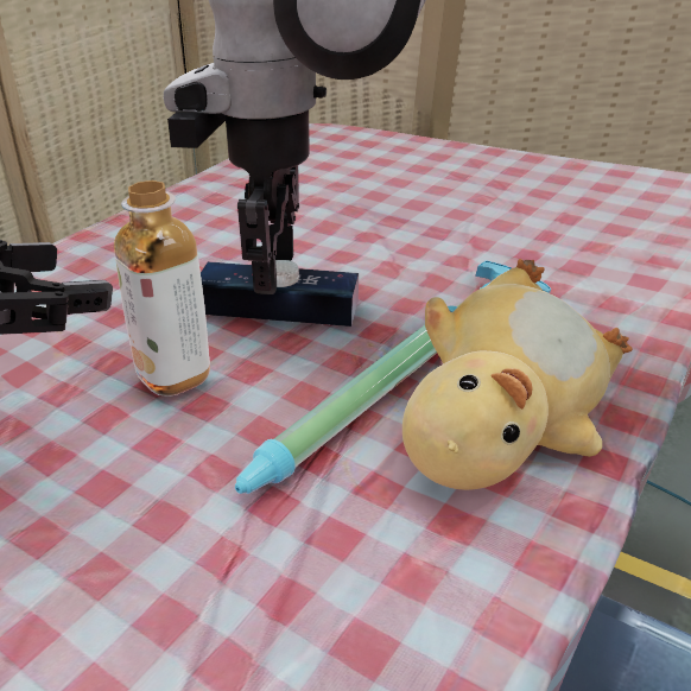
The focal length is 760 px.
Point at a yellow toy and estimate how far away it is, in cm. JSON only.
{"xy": [506, 400], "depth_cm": 49.8}
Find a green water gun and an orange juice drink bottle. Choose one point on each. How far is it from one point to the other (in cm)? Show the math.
Green water gun: at (394, 368), depth ≈ 64.4 cm
Orange juice drink bottle: at (147, 251), depth ≈ 58.9 cm
Offset across the image ≈ 22.1 cm
Depth offset = 64.4 - 58.9 = 5.5 cm
Total distance = √(offset across the image² + depth offset²) = √(22.1² + 5.5²) = 22.8 cm
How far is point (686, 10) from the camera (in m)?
1.219
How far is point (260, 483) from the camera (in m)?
0.548
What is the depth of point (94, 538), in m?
0.538
